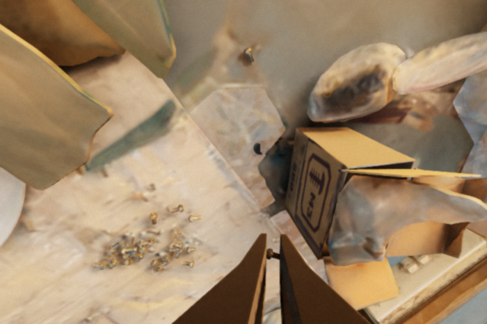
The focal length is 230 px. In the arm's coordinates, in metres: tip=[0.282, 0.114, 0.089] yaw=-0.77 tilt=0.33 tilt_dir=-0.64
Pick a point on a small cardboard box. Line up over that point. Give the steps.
Small cardboard box: pixel (351, 213)
Where the gripper would land: (246, 190)
Gap right in the image: about 0.041 m
Gap up in the image: about 0.014 m, ignoring height (the point only appears below the landing spot because of the viewpoint)
Image right, in the arm's axes = (cos(yaw), sin(yaw)) = (cos(-0.77), sin(-0.77)) = (0.718, -0.696)
Image up, in the arm's axes = (-sin(yaw), cos(yaw)) = (0.696, 0.718)
Move = gap right * image right + gap up * image up = 0.041 * (0.718, -0.696) + 0.014 * (0.696, 0.718) = (0.039, -0.018) m
Goal = tip + move = (0.282, 0.114) + (0.039, -0.018) = (0.321, 0.096) m
Length of the move = sqrt(0.039^2 + (-0.018)^2) = 0.043 m
Lined up already (within 0.02 m)? 0.043 >= 0.02, so no
